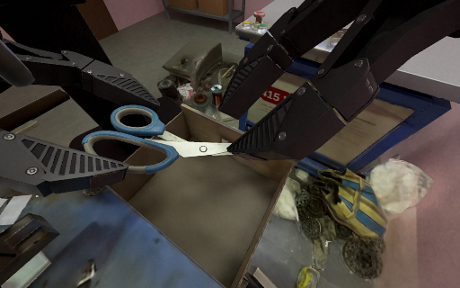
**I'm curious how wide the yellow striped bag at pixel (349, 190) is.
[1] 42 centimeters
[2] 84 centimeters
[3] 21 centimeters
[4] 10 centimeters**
3

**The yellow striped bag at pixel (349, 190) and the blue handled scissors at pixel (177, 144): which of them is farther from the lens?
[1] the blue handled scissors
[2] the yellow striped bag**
2

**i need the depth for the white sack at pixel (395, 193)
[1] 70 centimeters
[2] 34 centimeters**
1

